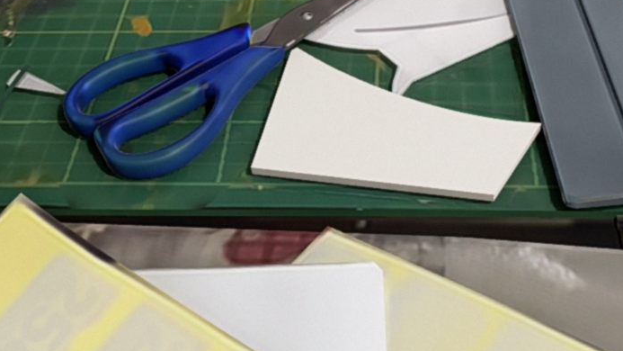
depth of the white offcut at (391, 146): 28.2 cm
the blue handled scissors at (224, 69) distance from viewpoint: 30.5 cm
the blue handled scissors at (224, 69) to the white offcut at (391, 146) straight line: 6.6 cm
lens-to-point at (19, 326) distance: 23.3 cm
3D distance between the point at (479, 185) and the point at (253, 316): 8.2 cm
distance from camera to the point at (413, 229): 26.8 cm
estimated 3D distance, the point at (138, 211) to the point at (19, 326): 5.7 cm
the point at (479, 185) distance to camera: 26.8 cm
